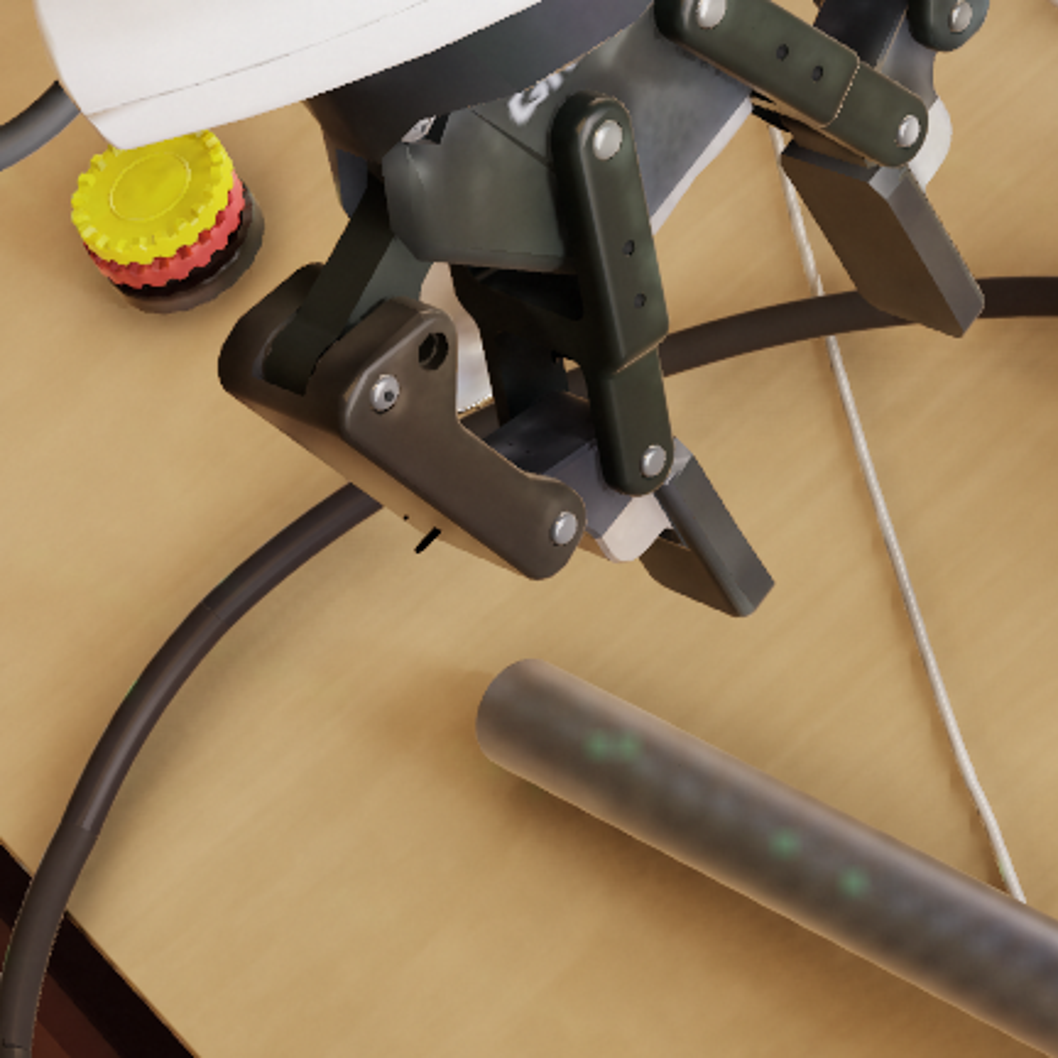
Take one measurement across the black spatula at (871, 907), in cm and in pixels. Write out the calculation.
Actual size: about 2.0 cm
Opposite edges: (849, 951), (904, 842)
Size in the image = sqrt((904 - 849)^2 + (951 - 842)^2) = 122 px
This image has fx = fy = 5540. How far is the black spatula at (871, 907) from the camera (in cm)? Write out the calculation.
Depth = focal length * actual size / size in the image = 5540 * 2.0 / 122 = 90.8 cm
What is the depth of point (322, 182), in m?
1.06
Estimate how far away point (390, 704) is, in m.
0.98
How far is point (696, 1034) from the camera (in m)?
0.92
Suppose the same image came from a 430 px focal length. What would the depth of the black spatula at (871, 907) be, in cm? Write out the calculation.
Depth = focal length * actual size / size in the image = 430 * 2.0 / 122 = 7.0 cm
